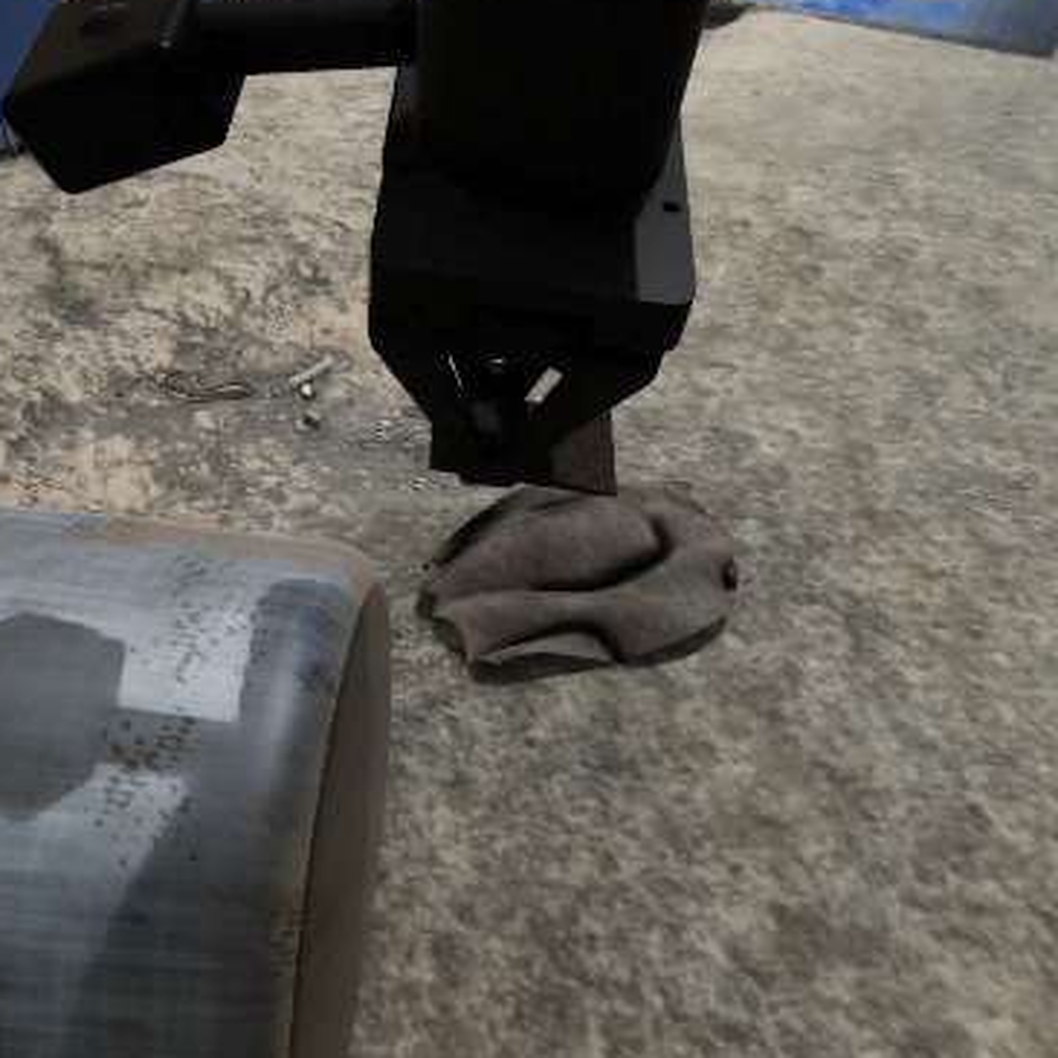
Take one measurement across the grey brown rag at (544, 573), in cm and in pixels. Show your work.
Real size ≈ 19.9 cm
Edges: (423, 576), (738, 570)
Apparent size = √((738 - 423)² + (576 - 570)²) = 315 px
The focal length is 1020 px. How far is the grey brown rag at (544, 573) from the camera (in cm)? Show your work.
Distance from the camera = focal length × real size / apparent size = 1020 × 19.9 / 315 = 64.4 cm
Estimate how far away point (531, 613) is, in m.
0.603
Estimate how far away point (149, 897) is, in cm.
26.0
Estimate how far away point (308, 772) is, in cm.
28.1
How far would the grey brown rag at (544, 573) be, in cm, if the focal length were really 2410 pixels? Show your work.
Distance from the camera = focal length × real size / apparent size = 2410 × 19.9 / 315 = 152.3 cm
